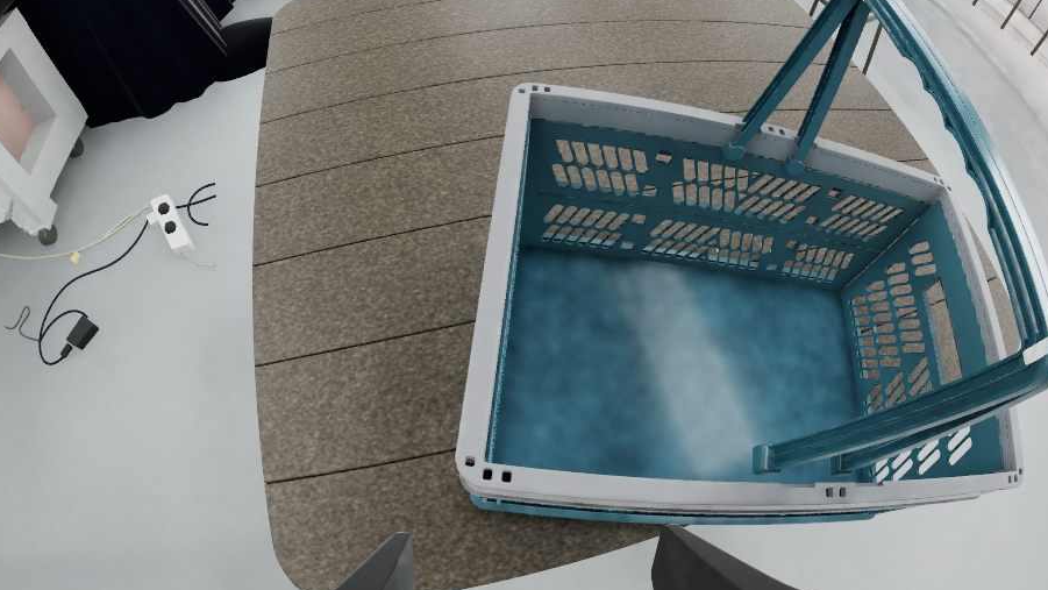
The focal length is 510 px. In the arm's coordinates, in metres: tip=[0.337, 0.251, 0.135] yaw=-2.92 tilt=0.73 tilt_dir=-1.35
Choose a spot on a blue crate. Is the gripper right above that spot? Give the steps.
Blue crate: at (694, 371)
Going straight down, the gripper lands at: (502, 544)
Error right in the image ≈ 0.135 m
Error up in the image ≈ 0.109 m
Image right, in the arm's axes = (cos(yaw), sin(yaw)) = (cos(-2.92), sin(-2.92)) = (-0.976, -0.220)
Image up, in the arm's axes = (-sin(yaw), cos(yaw)) = (0.220, -0.976)
Move = error right · image right + error up · image up = 0.135 · (-0.976, -0.220) + 0.109 · (0.220, -0.976) = (-0.108, -0.136) m
Goal = tip + move = (0.337, 0.251) + (-0.108, -0.136) = (0.229, 0.115) m
Length of the move = √((-0.108)² + (-0.136)²) = 0.174 m
Lined up (within 0.02 m)? 0.174 ≥ 0.02, so no
